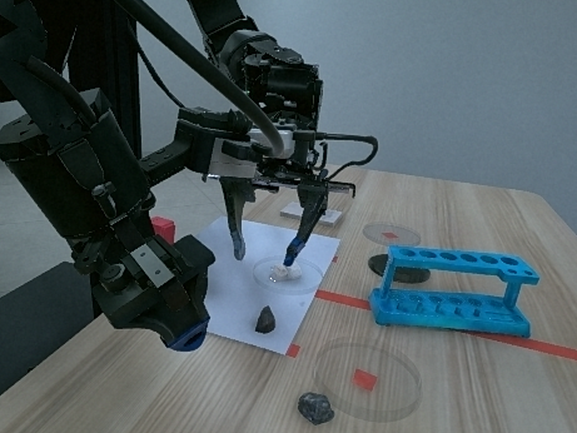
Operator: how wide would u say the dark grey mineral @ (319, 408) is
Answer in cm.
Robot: 2.5 cm
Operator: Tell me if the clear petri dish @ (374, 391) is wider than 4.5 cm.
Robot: yes
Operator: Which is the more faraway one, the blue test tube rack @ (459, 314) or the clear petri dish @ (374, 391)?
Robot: the blue test tube rack
